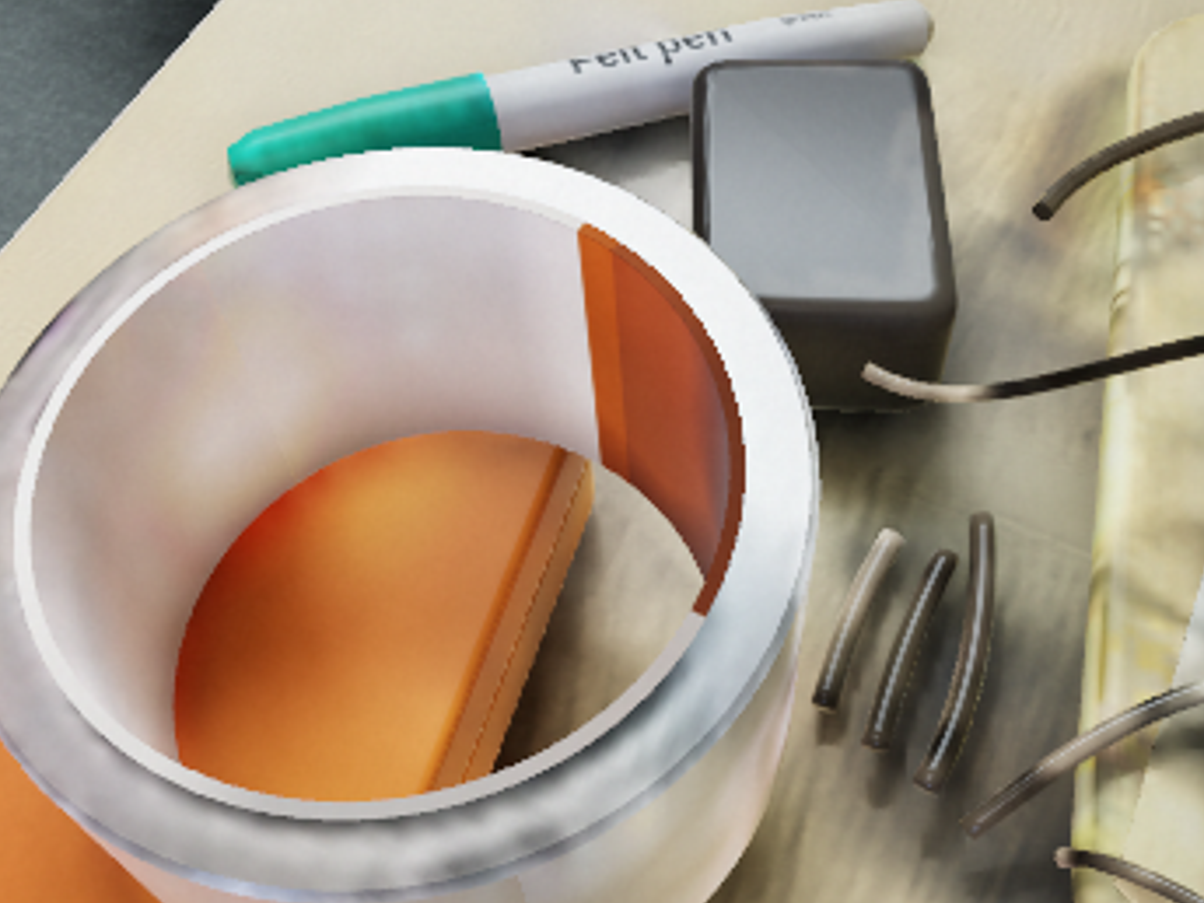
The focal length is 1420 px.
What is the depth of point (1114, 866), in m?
0.186
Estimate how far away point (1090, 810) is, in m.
0.193
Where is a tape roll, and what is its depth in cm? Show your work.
Position in the image: (299, 278)
Opposite edges: (117, 259), (729, 871)
Size in pixels = √((729 - 117)² + (871 - 259)²) = 865 px
True size ≈ 10.1 cm
Distance from the camera = focal length · true size / size in pixels = 1420 · 10.1 / 865 = 16.6 cm
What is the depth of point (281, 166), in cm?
26.6
